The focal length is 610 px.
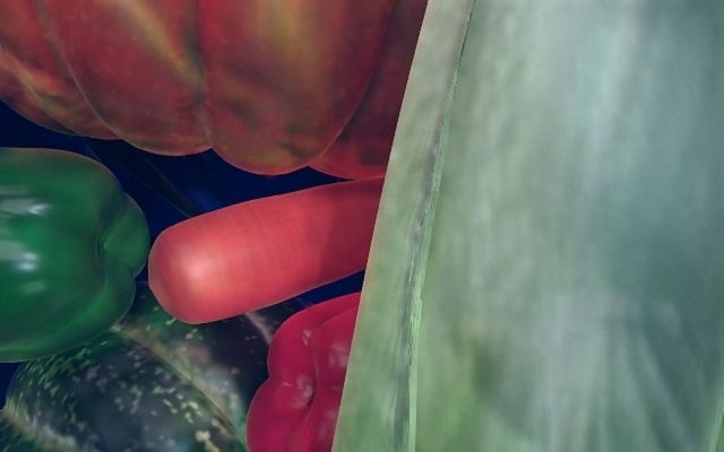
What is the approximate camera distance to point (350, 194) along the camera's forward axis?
209 mm

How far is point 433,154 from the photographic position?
3.80 inches

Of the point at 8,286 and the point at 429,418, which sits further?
the point at 8,286

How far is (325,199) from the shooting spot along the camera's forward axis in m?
0.20

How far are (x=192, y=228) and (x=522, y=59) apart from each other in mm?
126

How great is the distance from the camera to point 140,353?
20.7 cm

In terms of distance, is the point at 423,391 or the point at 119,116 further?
the point at 119,116

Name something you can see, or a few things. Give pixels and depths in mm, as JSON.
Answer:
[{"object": "carrot", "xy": [289, 232], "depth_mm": 194}]

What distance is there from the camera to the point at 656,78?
0.09m

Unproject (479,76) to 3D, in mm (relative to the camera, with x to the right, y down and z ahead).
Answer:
(19, -24, 97)

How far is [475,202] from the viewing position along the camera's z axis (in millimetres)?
92

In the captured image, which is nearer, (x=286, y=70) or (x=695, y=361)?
(x=695, y=361)

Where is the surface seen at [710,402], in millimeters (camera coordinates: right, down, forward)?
(59, 30, 102)

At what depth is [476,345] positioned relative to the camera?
8.8cm

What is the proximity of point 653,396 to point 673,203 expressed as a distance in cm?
3.0

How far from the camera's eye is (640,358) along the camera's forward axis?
0.09 metres

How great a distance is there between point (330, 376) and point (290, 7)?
96 mm
